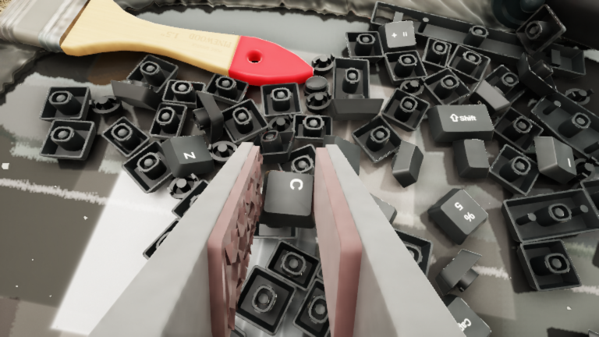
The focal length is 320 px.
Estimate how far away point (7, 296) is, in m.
0.12
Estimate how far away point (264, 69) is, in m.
0.15
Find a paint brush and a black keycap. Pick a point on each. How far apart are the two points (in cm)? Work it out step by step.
Paint brush: pixel (23, 19), depth ≈ 14.9 cm
Black keycap: pixel (540, 86), depth ≈ 14.9 cm
Gap across the image ≈ 24.4 cm
Depth gap = 14.9 - 14.9 = 0.0 cm
Straight-line distance = √(gap across the image² + depth gap²) = √(24.4² + 0.0²) = 24.4 cm
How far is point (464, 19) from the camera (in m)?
0.18
